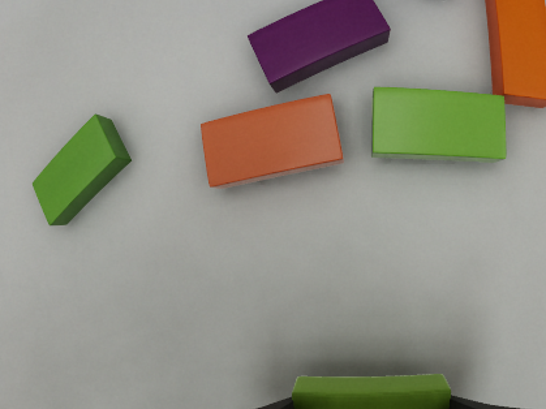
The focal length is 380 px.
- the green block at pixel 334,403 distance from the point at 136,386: 4.9 in
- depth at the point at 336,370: 6.4 in
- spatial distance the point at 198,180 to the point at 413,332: 4.8 in
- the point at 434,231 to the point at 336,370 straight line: 3.1 in
